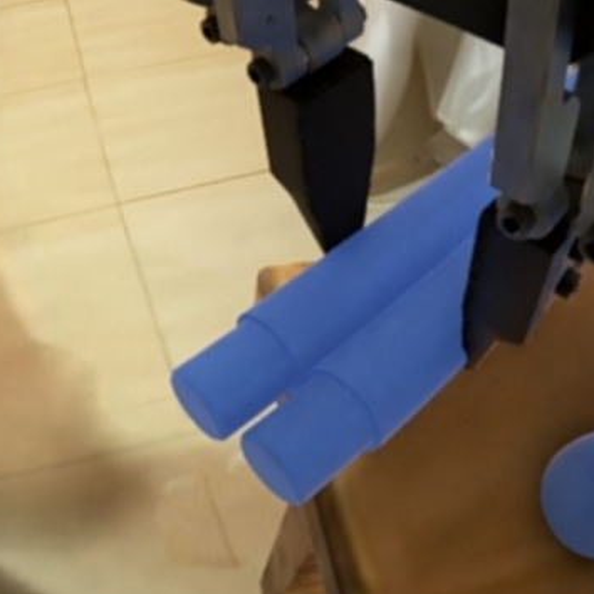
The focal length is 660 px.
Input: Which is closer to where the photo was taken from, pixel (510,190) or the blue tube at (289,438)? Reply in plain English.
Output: Going with pixel (510,190).
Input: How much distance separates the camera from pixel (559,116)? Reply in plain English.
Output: I'd say 2.8 inches.
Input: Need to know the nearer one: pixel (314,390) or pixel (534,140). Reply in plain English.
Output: The closer one is pixel (534,140).
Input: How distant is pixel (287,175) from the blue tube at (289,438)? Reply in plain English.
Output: It comes to 2.1 inches.
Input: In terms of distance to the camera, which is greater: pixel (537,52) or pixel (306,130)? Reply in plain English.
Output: Pixel (306,130), it's more distant.
